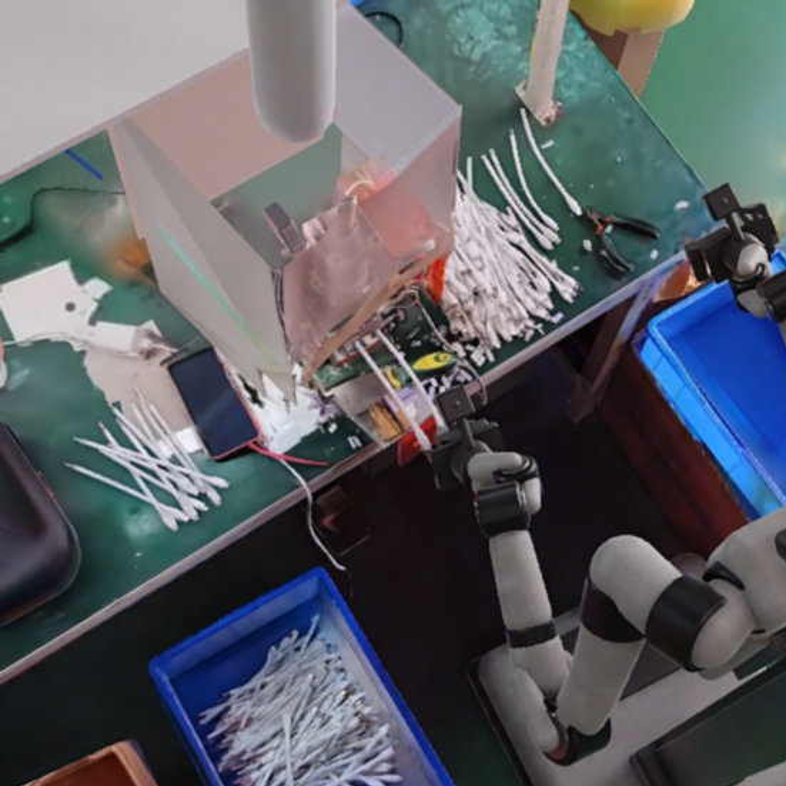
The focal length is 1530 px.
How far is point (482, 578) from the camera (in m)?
2.951
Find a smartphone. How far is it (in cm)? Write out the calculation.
Position in the image: (201, 398)
Edge pixels: (190, 355), (238, 449)
Size in pixels = sqrt((238 - 190)^2 + (449 - 355)^2) = 106 px
Actual size: about 15.8 cm
Distance = focal length * actual size / size in pixels = 1530 * 15.8 / 106 = 228.1 cm
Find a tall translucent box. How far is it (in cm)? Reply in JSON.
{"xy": [330, 163], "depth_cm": 172.0}
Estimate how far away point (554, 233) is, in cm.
237.1
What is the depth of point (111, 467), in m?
2.172
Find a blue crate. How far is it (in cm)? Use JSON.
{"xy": [684, 314], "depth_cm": 268.9}
